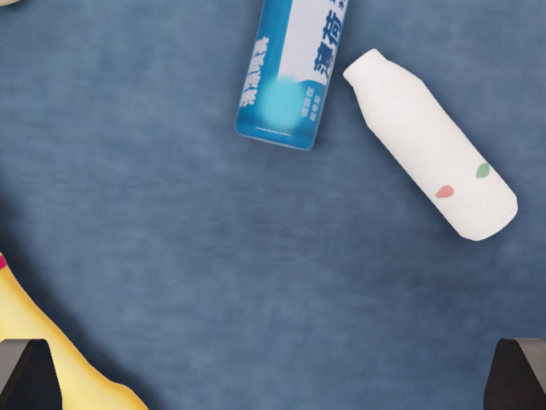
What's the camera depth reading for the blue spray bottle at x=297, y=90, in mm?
about 288 mm
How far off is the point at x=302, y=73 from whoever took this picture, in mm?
about 288 mm
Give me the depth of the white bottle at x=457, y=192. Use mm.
about 300 mm
